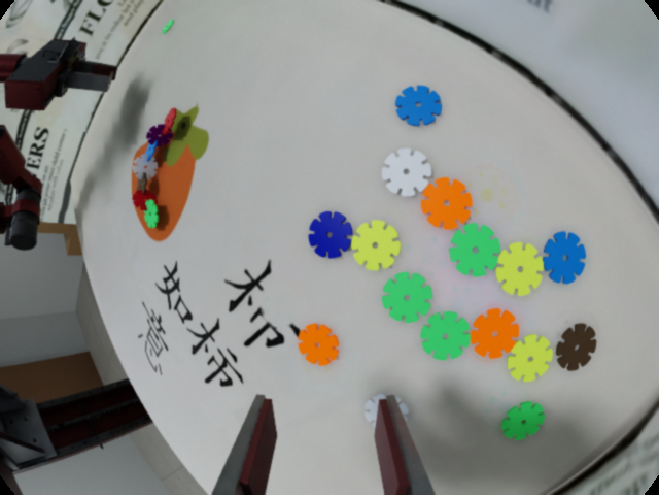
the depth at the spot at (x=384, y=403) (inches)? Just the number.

3.6

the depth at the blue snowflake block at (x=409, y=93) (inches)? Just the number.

6.7

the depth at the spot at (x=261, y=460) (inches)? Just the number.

2.8

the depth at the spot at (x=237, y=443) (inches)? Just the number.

2.7

